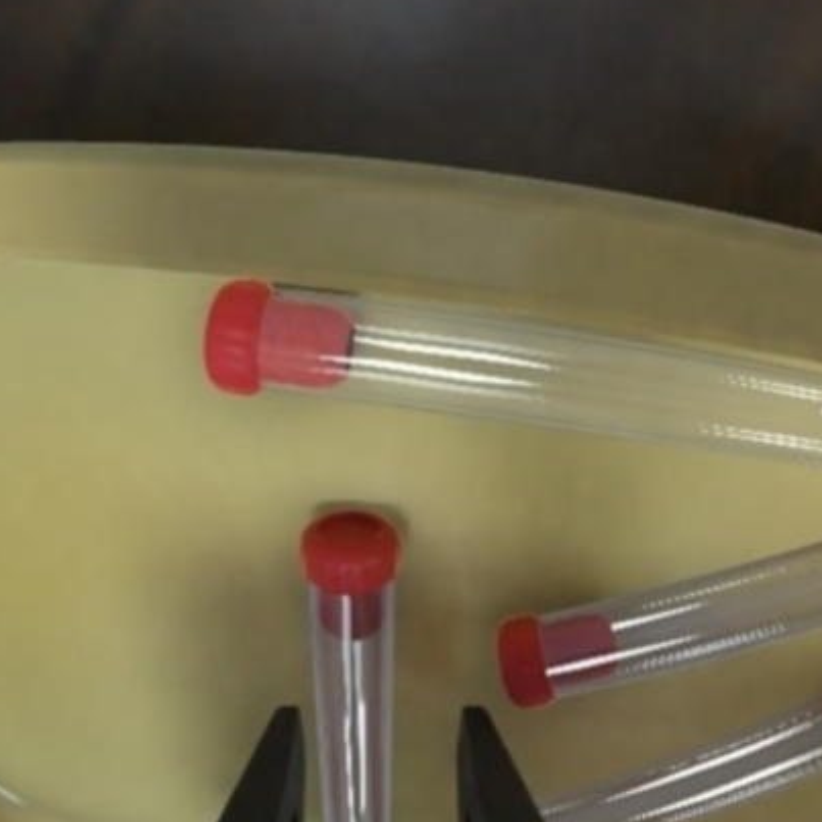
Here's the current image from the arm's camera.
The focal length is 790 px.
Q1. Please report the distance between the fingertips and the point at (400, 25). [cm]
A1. 9.7 centimetres.

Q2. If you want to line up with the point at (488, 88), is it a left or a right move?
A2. Right.

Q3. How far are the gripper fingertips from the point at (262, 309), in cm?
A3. 6.6 centimetres.

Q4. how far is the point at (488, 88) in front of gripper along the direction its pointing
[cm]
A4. 2.5 centimetres.

